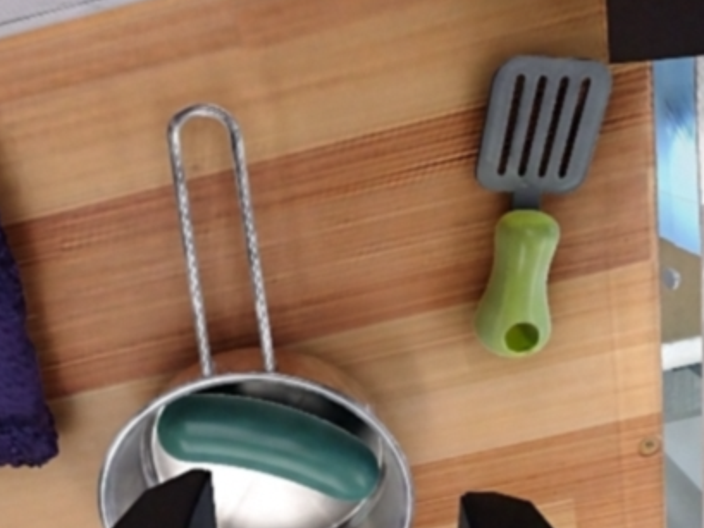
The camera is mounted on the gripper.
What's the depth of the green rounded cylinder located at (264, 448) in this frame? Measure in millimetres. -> 163 mm
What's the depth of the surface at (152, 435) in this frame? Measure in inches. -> 7.4 in
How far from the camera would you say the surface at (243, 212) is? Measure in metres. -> 0.138 m
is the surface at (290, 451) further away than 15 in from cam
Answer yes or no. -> no
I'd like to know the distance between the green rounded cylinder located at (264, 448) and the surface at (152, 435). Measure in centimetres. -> 5.0 cm
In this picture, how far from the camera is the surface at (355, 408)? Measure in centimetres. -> 15.5 cm
